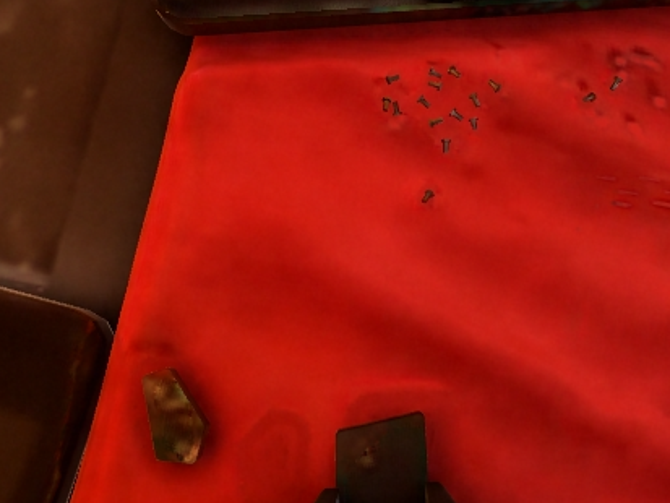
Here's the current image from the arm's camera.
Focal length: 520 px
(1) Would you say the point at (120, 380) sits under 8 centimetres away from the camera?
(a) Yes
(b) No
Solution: (b)
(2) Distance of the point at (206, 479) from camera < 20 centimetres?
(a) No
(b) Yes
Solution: (b)
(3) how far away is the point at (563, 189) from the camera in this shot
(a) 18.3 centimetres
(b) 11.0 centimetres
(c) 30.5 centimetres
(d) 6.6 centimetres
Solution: (b)
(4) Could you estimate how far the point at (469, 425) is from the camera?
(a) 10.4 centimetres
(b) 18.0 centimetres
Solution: (a)
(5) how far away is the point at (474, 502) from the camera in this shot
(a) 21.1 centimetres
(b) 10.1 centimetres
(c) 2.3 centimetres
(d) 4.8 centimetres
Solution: (b)
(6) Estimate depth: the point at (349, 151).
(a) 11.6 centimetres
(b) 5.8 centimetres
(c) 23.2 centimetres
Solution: (a)
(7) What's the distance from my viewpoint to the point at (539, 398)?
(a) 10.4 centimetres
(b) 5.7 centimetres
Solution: (a)
